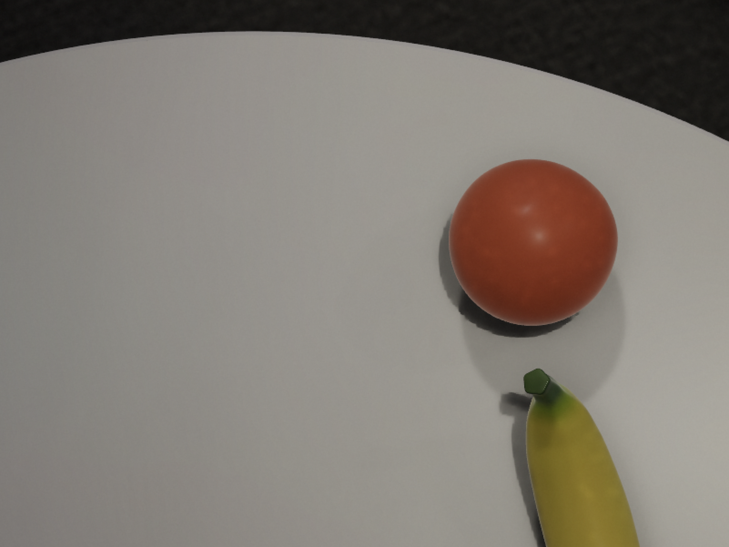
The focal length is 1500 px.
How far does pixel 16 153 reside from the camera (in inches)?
28.47

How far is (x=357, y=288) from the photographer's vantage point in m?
0.690

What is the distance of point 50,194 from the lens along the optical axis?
71.7 centimetres

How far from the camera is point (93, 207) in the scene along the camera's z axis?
71.3cm

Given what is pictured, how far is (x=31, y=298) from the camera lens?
0.710 metres

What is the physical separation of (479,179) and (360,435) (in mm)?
130

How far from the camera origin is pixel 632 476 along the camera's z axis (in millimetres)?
660

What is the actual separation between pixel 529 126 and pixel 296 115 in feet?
0.360

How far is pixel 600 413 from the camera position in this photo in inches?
26.23

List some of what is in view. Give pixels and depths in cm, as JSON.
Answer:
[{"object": "orange", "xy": [551, 260], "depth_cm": 61.4}]

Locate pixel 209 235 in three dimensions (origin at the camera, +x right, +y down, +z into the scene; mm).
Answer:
(-73, -18, 704)

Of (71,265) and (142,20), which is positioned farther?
(142,20)

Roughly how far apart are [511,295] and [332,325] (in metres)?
0.102

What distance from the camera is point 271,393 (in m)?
0.687

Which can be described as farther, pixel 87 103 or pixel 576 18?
pixel 576 18

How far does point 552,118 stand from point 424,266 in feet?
0.297

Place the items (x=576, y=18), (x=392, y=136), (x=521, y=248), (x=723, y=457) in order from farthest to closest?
(x=576, y=18), (x=392, y=136), (x=723, y=457), (x=521, y=248)

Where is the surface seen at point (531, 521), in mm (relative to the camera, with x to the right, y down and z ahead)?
(74, 109, 662)
